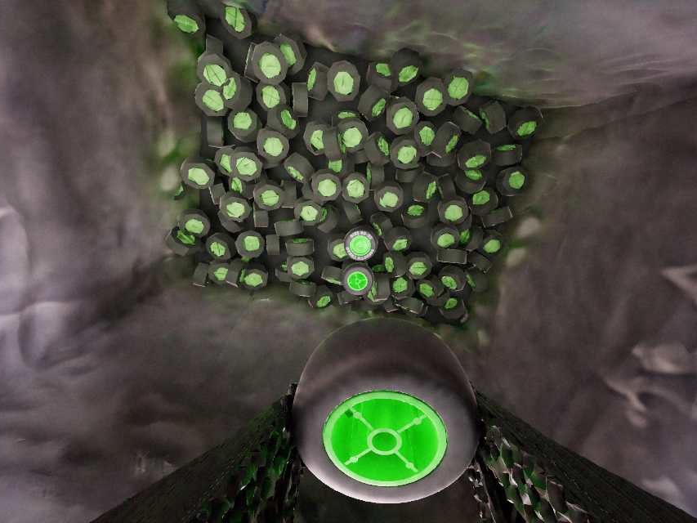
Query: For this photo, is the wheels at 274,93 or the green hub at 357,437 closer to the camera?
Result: green hub
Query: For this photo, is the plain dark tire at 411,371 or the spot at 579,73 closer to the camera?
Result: plain dark tire at 411,371
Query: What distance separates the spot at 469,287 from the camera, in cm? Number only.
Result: 57.1
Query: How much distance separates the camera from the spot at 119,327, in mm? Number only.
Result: 383
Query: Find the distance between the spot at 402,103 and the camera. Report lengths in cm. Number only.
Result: 40.3
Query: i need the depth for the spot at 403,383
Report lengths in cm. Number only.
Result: 6.6
